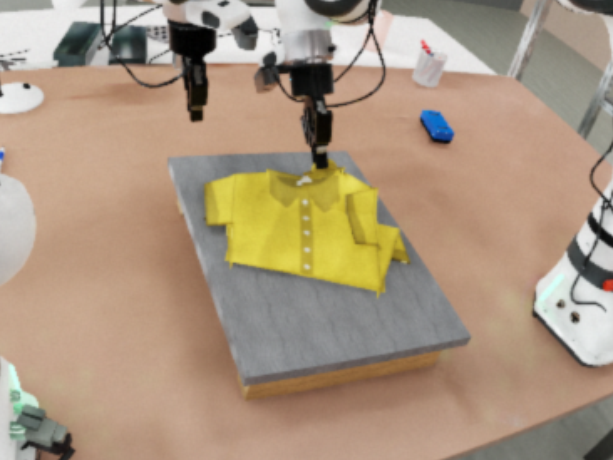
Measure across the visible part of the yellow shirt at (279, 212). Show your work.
Physical size ≈ 33.5 cm
Edges: (204, 197), (401, 237)
Apparent size = √((401 − 204)² + (237 − 197)²) = 201 px
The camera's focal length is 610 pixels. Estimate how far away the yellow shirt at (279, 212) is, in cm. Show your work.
Distance = focal length × physical size / apparent size = 610 × 33.5 / 201 = 101.7 cm
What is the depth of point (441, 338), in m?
0.862
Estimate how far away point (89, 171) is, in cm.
116.6
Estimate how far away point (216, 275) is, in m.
0.885
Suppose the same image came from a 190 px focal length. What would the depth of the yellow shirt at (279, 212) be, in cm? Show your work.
Distance = focal length × physical size / apparent size = 190 × 33.5 / 201 = 31.7 cm
